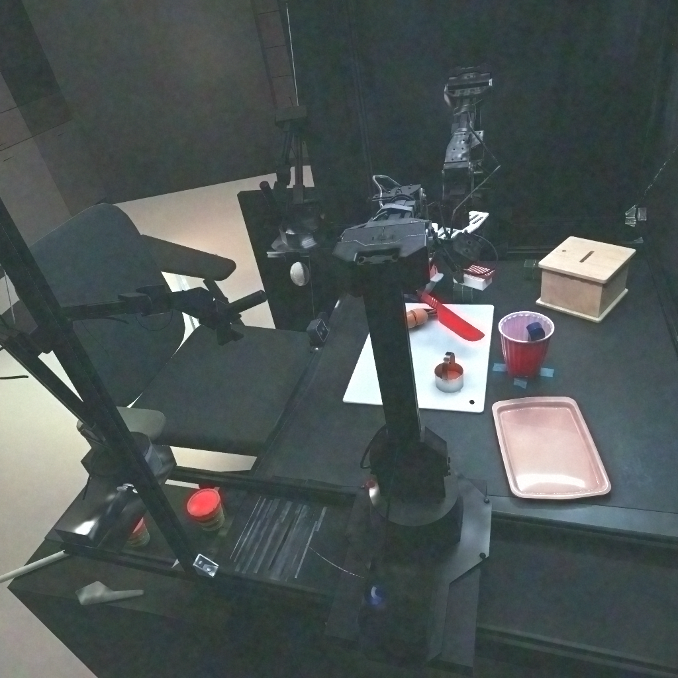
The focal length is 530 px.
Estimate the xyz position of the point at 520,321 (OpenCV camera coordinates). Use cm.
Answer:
(35.6, -3.4, 103.9)

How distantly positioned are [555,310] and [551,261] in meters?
0.112

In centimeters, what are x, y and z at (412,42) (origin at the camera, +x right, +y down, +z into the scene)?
(18.9, -76.5, 136.4)

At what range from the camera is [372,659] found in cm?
63.7

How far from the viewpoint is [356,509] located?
80.8 cm

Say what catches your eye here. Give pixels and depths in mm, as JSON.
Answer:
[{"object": "red plastic cup", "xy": [520, 358], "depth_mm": 991}, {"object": "silver metal container", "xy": [455, 383], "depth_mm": 1020}, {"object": "wooden box", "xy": [584, 294], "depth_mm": 1132}, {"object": "flat tray", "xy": [567, 449], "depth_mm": 882}, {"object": "red-topped container", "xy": [211, 520], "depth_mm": 1040}]

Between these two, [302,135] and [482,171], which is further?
[302,135]

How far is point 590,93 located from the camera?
131.7cm

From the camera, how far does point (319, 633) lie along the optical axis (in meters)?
0.918

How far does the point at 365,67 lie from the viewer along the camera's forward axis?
1442 millimetres

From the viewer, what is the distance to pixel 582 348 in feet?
3.547

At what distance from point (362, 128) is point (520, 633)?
1301 millimetres

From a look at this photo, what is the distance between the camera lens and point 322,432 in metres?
1.014

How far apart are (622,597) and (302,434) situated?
22.46 inches

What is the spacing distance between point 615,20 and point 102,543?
1.518 m

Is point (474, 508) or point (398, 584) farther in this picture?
point (474, 508)

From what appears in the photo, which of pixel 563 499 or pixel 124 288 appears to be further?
pixel 124 288

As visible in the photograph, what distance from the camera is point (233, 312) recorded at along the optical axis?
1002 mm
